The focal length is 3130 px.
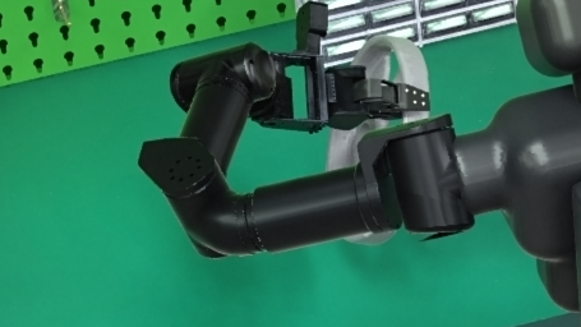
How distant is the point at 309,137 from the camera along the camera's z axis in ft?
15.679

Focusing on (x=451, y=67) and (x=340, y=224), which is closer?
(x=340, y=224)

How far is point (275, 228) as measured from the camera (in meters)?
3.819

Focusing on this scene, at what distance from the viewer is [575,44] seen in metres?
3.727

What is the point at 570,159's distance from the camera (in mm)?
3719

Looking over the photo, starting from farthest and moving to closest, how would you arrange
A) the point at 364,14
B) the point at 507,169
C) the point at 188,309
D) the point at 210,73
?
the point at 364,14 → the point at 188,309 → the point at 210,73 → the point at 507,169

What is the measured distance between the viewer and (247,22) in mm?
5026

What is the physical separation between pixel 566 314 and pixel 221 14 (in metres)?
0.925

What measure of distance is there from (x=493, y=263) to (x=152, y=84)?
0.740m

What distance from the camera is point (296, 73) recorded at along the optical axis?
16.160 feet

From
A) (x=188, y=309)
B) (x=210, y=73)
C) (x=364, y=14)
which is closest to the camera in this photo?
(x=210, y=73)

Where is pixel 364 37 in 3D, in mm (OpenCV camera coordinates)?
(116, -197, 4913)

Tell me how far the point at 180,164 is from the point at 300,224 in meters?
0.184

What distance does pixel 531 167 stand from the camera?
3.720m

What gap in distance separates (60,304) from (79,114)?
1.585 feet

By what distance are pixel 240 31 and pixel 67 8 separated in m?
0.298

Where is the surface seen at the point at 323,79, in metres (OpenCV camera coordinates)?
(0.044, -0.112, 4.195)

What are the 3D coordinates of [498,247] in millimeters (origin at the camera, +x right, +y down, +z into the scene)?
(299, 120, 4504)

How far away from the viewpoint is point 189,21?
499.7 cm

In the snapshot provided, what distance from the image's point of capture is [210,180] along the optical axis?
386.3 cm

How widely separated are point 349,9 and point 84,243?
0.592 metres

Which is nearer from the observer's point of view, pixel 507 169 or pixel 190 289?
pixel 507 169

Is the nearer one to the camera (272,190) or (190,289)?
(272,190)
